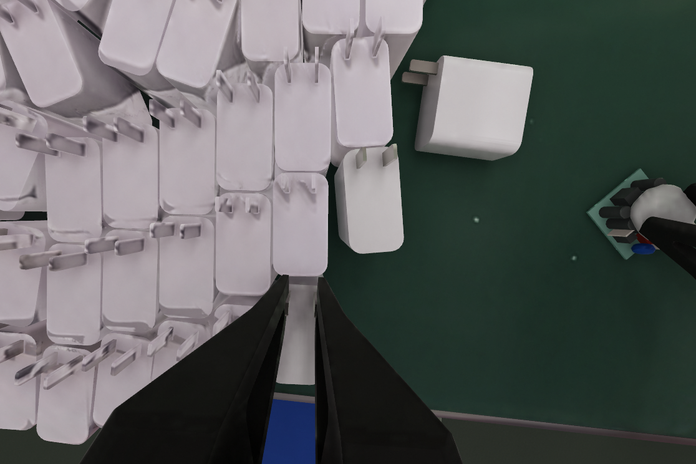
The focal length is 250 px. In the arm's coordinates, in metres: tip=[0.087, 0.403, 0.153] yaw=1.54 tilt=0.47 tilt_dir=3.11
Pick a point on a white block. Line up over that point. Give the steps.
White block: at (130, 166)
Spot straight below the gripper: (306, 262)
Offset right in the image ≈ -0.088 m
Offset up in the image ≈ 0.050 m
Image right, in the arm's axes = (cos(yaw), sin(yaw)) = (cos(1.54), sin(1.54)) = (0.031, 1.000)
Image up, in the arm's axes = (-sin(yaw), cos(yaw)) = (-1.000, 0.031)
Move = offset right × image right + offset up × image up = -0.088 × (0.031, 1.000) + 0.050 × (-1.000, 0.031) = (-0.053, -0.086) m
Target = tip + move = (0.087, 0.403) + (-0.053, -0.086) = (0.034, 0.317) m
Distance to move = √((-0.053)² + (-0.086)²) = 0.101 m
Lined up before moving (within 0.02 m)? 0.101 ≥ 0.02, so no
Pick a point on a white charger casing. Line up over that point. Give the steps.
White charger casing: at (474, 99)
Spot straight below the gripper: (306, 262)
Offset right in the image ≈ 0.089 m
Offset up in the image ≈ 0.105 m
Image right, in the arm's axes = (cos(yaw), sin(yaw)) = (cos(1.54), sin(1.54)) = (0.031, 1.000)
Image up, in the arm's axes = (-sin(yaw), cos(yaw)) = (-1.000, 0.031)
Move = offset right × image right + offset up × image up = 0.089 × (0.031, 1.000) + 0.105 × (-1.000, 0.031) = (-0.102, 0.092) m
Target = tip + move = (0.087, 0.403) + (-0.102, 0.092) = (-0.015, 0.495) m
Distance to move = √((-0.102)² + 0.092²) = 0.137 m
Lined up before moving (within 0.02 m)? 0.137 ≥ 0.02, so no
